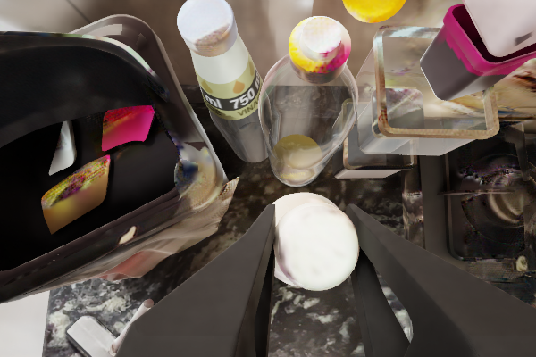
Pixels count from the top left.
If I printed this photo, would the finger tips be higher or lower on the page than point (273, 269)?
In the photo, the finger tips appear higher than point (273, 269).
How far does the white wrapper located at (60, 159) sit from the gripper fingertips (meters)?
0.268 m in a straight line.
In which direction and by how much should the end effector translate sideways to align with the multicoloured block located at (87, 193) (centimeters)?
19.5 cm left.
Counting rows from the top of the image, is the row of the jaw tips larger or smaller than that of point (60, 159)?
The row number is larger for the jaw tips.
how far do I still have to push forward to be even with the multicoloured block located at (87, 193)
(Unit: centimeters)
Something like 12.1 cm.
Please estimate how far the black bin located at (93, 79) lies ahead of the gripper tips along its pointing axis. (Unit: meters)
Approx. 0.103 m.
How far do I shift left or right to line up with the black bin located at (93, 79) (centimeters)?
Should be 14.0 cm left.
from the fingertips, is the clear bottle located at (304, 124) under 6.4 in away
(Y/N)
Y
